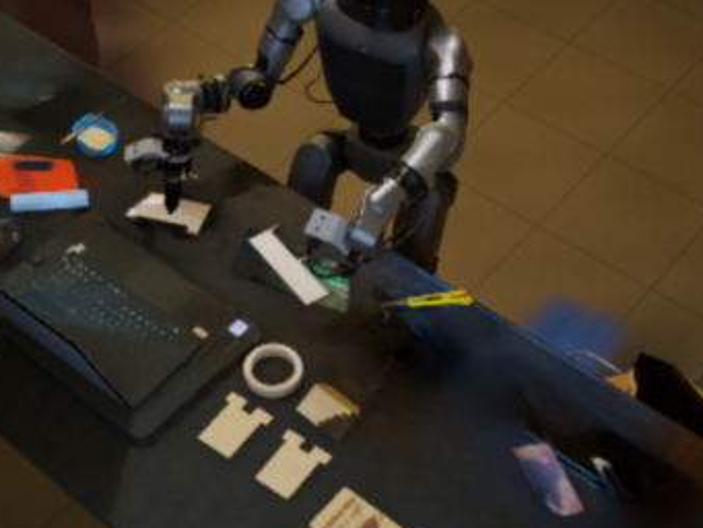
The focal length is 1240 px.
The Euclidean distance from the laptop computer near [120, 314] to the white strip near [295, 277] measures 0.32 m.
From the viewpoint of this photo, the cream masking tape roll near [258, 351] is 2.09 m away.
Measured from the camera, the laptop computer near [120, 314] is 2.12 m away.
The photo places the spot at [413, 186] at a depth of 1.98 m.
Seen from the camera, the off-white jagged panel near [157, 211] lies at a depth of 2.31 m.
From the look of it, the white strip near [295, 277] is 2.21 m from the camera.
